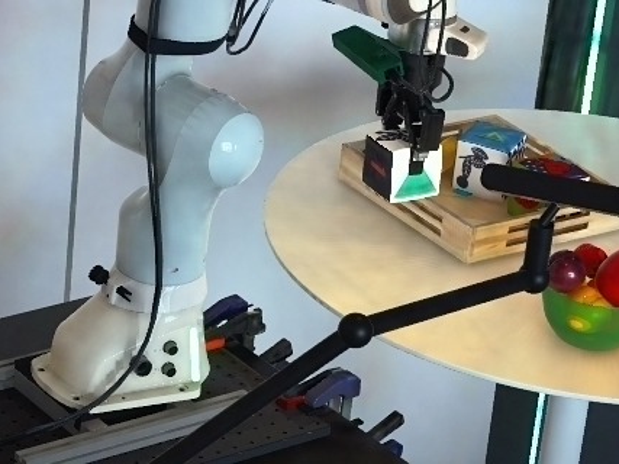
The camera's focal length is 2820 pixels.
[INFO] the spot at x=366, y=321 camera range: 10 ft
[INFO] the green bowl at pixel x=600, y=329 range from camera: 12 ft
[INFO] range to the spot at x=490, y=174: 10 ft
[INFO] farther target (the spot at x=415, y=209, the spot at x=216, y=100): the spot at x=415, y=209
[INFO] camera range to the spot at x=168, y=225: 11 ft
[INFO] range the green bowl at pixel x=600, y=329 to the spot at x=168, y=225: 2 ft
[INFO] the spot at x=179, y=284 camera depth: 11 ft
